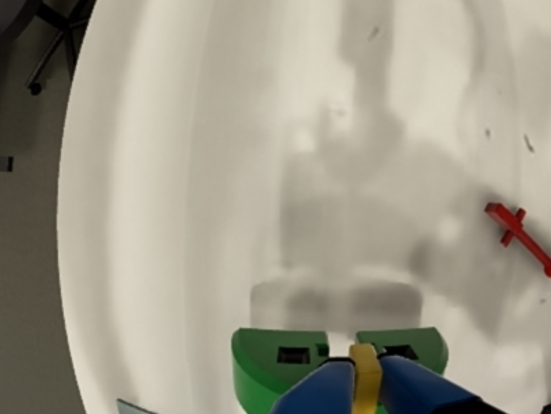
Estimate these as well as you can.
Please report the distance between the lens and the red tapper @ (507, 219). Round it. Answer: 5 inches.
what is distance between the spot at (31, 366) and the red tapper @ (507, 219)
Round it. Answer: 75 inches.
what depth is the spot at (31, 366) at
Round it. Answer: 43 inches.
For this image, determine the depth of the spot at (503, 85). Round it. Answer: 5 inches.
